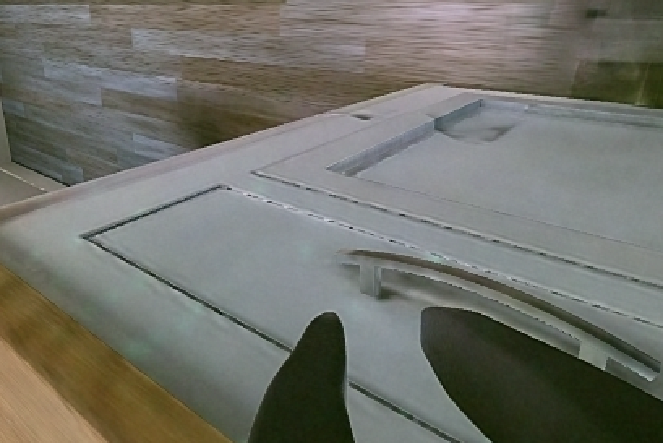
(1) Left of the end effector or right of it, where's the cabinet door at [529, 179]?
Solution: right
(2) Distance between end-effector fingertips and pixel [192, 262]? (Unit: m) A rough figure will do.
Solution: ~0.16 m
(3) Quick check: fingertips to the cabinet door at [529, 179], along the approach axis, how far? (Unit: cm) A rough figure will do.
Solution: ~30 cm
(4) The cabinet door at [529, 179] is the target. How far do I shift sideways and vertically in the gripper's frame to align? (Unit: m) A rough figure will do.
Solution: right by 0.21 m, up by 0.02 m
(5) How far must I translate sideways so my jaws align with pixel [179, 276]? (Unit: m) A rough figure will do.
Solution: left by 0.09 m
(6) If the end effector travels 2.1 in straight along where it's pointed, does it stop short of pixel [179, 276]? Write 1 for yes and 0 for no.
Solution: 1
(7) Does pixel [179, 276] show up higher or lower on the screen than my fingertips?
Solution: higher
